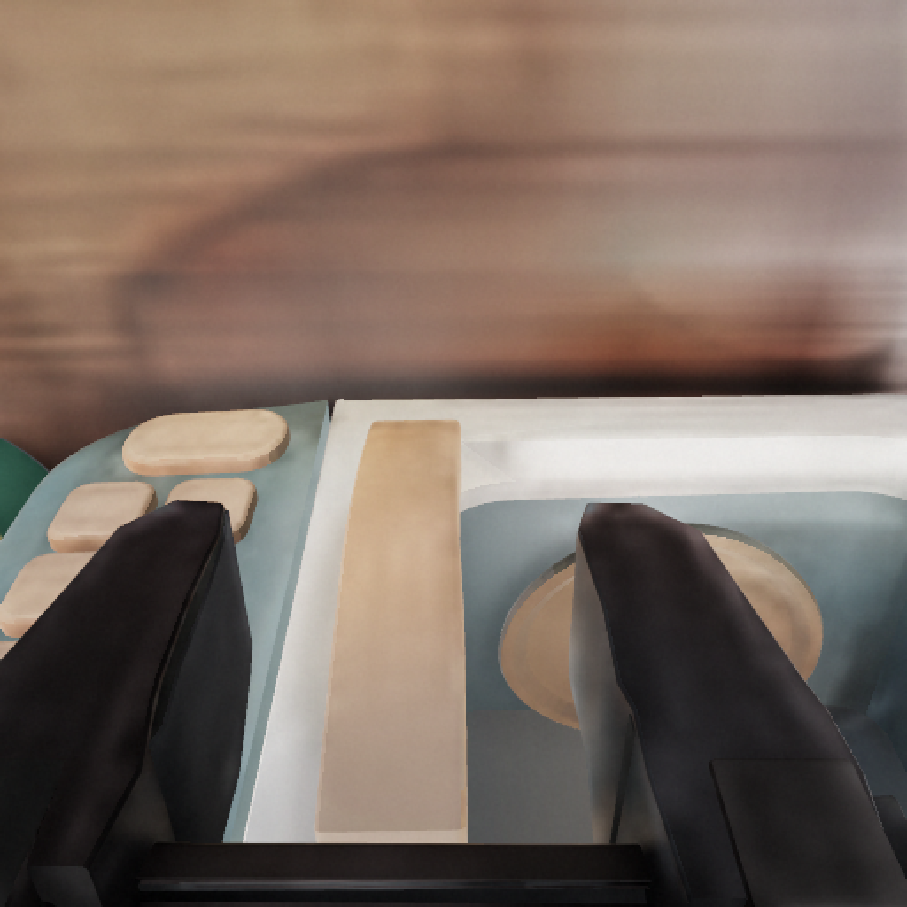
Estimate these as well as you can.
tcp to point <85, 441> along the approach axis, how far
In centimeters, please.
10.6 cm.

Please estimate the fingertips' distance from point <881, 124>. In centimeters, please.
14.1 cm.

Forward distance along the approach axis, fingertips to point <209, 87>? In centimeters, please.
10.4 cm.

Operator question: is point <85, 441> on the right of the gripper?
No.

